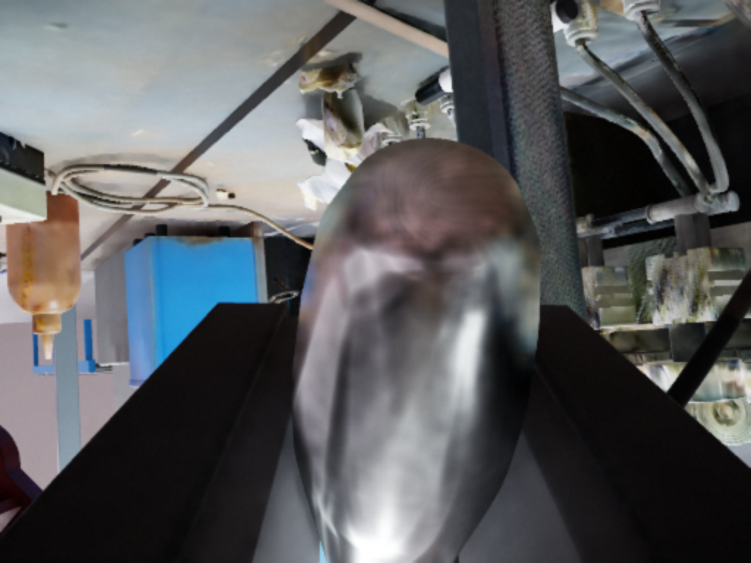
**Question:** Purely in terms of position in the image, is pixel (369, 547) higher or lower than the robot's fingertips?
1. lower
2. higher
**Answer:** 1

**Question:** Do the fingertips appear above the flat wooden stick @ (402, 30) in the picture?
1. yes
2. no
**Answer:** 2

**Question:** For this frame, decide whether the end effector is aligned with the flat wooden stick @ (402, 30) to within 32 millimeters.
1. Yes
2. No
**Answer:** 2

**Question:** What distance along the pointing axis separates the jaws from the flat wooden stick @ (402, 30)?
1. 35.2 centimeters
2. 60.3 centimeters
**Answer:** 1

